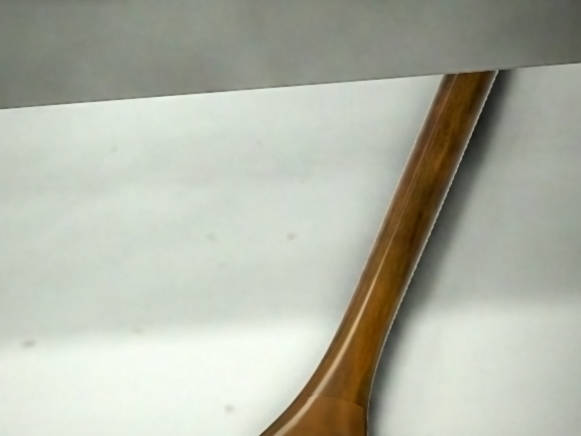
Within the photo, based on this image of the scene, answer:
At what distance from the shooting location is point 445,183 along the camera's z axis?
0.53 m

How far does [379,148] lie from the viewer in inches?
21.75

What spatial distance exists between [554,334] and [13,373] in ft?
0.40

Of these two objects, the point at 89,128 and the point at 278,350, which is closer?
the point at 278,350

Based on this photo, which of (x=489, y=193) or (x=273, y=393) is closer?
(x=273, y=393)

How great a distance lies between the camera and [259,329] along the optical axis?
507 millimetres

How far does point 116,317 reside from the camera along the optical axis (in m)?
0.51

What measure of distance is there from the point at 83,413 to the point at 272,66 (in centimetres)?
9.8

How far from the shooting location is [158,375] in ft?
1.63

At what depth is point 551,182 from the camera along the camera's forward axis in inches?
21.34

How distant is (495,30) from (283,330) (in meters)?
0.10

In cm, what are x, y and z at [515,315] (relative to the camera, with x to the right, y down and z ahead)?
(5.2, 2.2, 50.9)

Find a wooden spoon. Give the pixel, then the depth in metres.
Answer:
(450, 111), 0.542 metres

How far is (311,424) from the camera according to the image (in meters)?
0.47

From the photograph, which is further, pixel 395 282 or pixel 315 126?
pixel 315 126

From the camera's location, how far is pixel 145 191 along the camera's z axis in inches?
21.36

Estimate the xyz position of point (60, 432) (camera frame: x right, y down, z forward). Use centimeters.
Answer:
(-5.1, 4.7, 48.5)

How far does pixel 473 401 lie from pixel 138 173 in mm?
110
